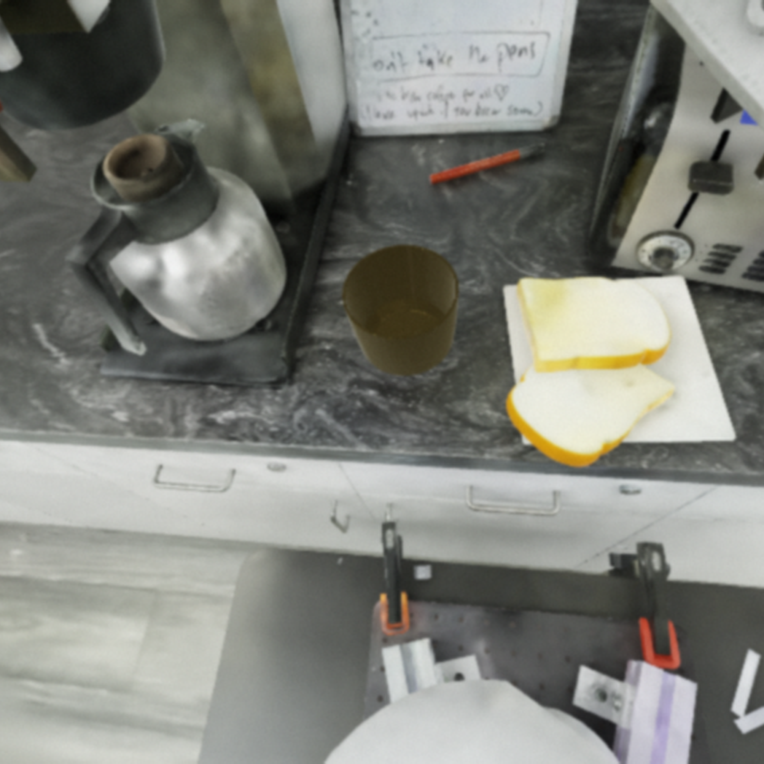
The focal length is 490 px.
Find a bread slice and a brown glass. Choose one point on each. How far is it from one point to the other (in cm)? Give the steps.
Bread slice: pixel (586, 304), depth ≈ 48.1 cm
Brown glass: pixel (413, 288), depth ≈ 52.7 cm
Offset across the image ≈ 17.0 cm
Depth offset = 52.7 − 48.1 = 4.6 cm
Straight-line distance = √(offset across the image² + depth offset²) = √(17.0² + 4.6²) = 17.6 cm
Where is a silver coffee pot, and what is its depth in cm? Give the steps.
Position in the image: (190, 241)
Opposite edges: (90, 298), (251, 191)
Apparent size = √((251 − 90)² + (298 − 191)²) = 193 px
True size ≈ 18.2 cm
Distance = focal length × true size / apparent size = 490 × 18.2 / 193 = 46.2 cm
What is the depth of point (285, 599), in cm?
54.2
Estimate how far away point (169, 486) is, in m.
0.620
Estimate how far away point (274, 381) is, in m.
0.515
